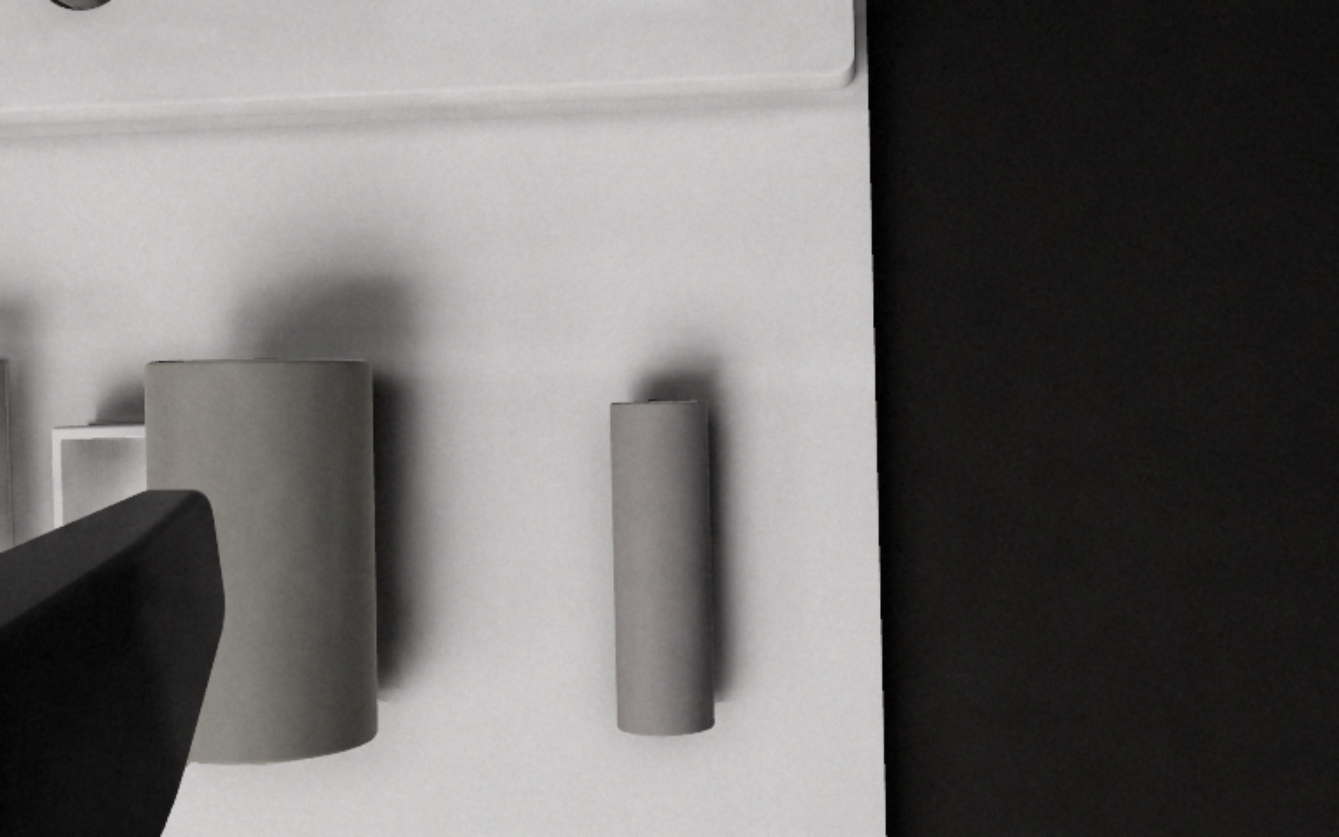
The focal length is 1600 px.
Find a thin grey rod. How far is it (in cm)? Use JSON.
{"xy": [661, 483], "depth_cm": 23.8}
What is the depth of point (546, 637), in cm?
25.5
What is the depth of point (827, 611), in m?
0.251
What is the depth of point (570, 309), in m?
0.254
